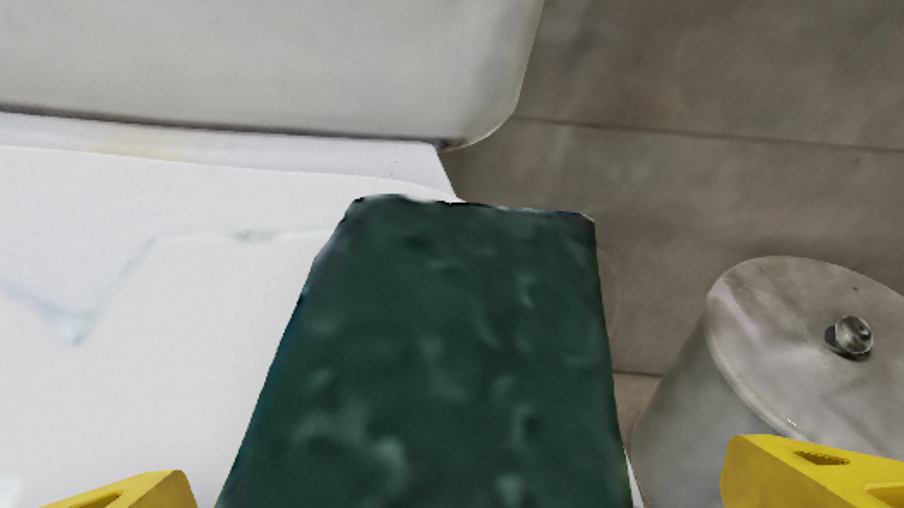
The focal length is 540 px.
How far ahead of the fingertips is the waste bin lid at column 894, row 402, measured along the gripper's pointing direction in centimeters? Just the number.
Answer:
23
From the TCP, which is closer: the spot at pixel column 35, row 93 or the spot at pixel column 426, row 223?
Answer:
spot at pixel column 426, row 223
hmm, the waste bin lid at column 894, row 402... left of my hand or right?
Answer:
right
Which way, up or down in its own camera frame, should the end effector shift to point directly at the spot at pixel column 445, row 388?
Answer:
up
